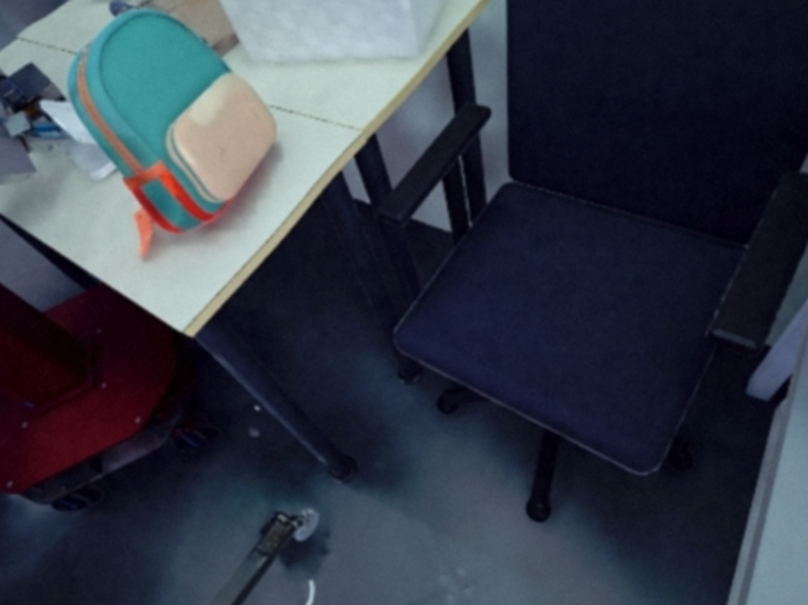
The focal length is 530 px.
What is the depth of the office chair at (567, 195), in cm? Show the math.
True size ≈ 53.7 cm
Edges: (436, 139), (788, 291)
Apparent size = √((788 - 436)² + (291 - 139)²) = 383 px
Distance = focal length × true size / apparent size = 530 × 53.7 / 383 = 74.3 cm
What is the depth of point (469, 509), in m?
1.204
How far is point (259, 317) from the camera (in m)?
1.675
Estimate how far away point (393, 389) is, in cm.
141.7
